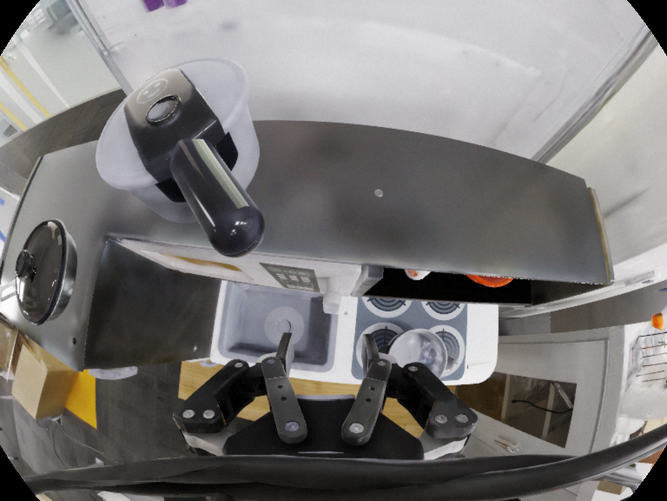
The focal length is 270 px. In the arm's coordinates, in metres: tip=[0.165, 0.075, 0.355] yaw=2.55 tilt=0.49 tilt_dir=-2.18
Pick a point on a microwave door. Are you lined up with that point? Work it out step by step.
Microwave door: at (237, 270)
Spot straight below the gripper: (329, 337)
Error right in the picture ~ -0.115 m
Error up in the picture ~ 0.082 m
Picture right, in the arm's axes = (cos(yaw), sin(yaw)) = (cos(2.55), sin(2.55)) = (-0.830, 0.558)
Picture up, in the arm's axes = (-sin(yaw), cos(yaw)) = (-0.558, -0.830)
Move = error right * picture right + error up * picture up = -0.115 * (-0.830, 0.558) + 0.082 * (-0.558, -0.830) = (0.050, -0.132) m
Goal = tip + move = (0.165, 0.075) + (0.050, -0.132) = (0.215, -0.057) m
Distance to move = sqrt(0.050**2 + (-0.132)**2) = 0.141 m
Lined up (within 0.02 m)? 0.141 >= 0.02, so no
